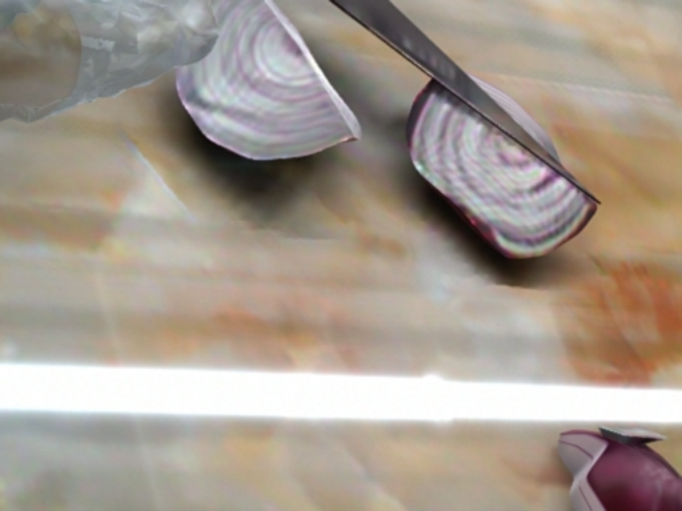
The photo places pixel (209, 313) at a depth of 75 centimeters.
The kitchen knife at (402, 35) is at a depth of 85 centimeters.
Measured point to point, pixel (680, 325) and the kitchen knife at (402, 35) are 17 centimeters apart.
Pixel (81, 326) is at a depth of 71 centimeters.
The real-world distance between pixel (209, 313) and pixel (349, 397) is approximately 6 centimeters.
